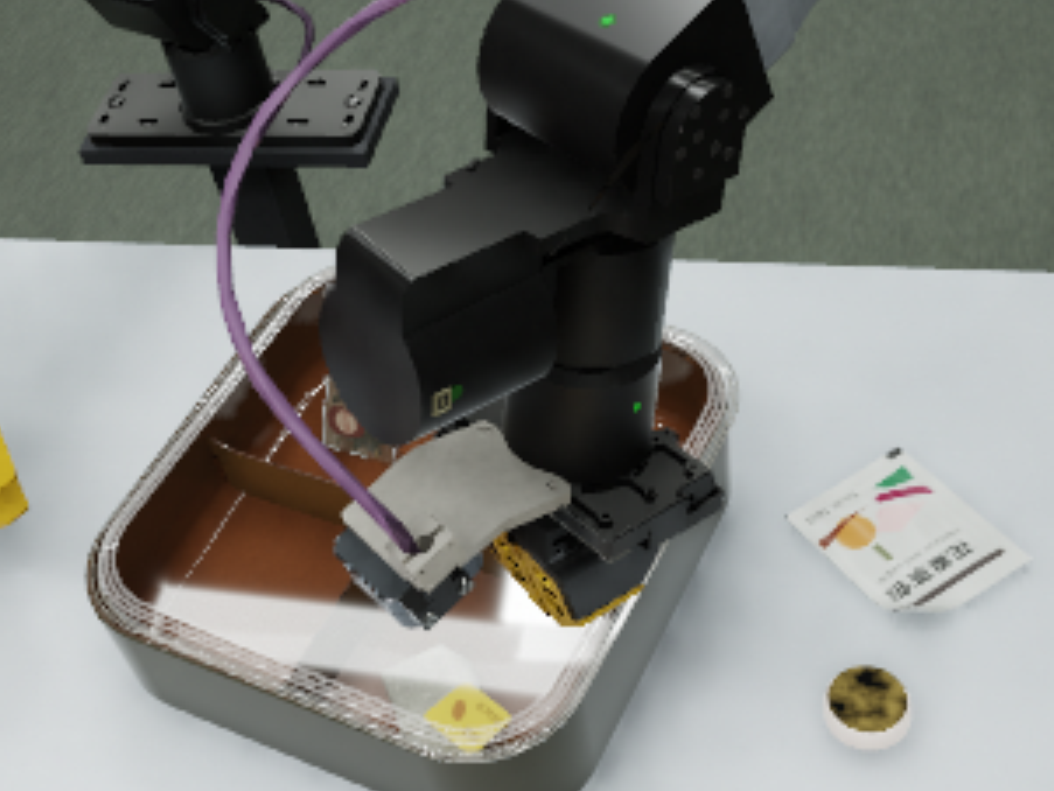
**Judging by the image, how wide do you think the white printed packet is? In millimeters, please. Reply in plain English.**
Around 85 mm, I'd say.

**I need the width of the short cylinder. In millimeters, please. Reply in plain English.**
About 36 mm across.

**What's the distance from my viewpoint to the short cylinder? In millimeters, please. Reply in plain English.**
Depth: 687 mm.

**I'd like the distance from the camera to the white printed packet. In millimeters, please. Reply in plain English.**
Roughly 756 mm.

